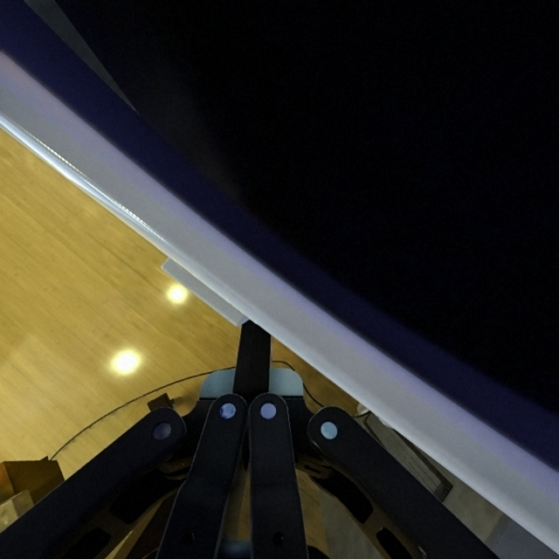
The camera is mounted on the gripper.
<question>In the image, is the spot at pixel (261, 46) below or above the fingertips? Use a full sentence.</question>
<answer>In the image, the spot at pixel (261, 46) is above the fingertips.</answer>
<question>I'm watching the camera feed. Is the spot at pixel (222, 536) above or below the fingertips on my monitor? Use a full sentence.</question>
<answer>The spot at pixel (222, 536) appears below the fingertips in the image.</answer>
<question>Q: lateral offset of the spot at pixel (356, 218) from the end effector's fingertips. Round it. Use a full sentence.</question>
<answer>The side-to-side move that centers the gripper on the spot at pixel (356, 218) is 9 cm to the right.</answer>
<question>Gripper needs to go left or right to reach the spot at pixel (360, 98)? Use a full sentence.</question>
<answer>To grasp the spot at pixel (360, 98), the jaws have to slide right.</answer>
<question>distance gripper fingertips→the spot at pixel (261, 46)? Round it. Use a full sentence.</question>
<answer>The straight-line distance between the gripper tips and the spot at pixel (261, 46) is 17 cm.</answer>
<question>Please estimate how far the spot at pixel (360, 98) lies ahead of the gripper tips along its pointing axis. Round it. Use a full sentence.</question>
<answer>Moving straight along its axis, the tool tip reaches the level of the spot at pixel (360, 98) after 10 cm.</answer>
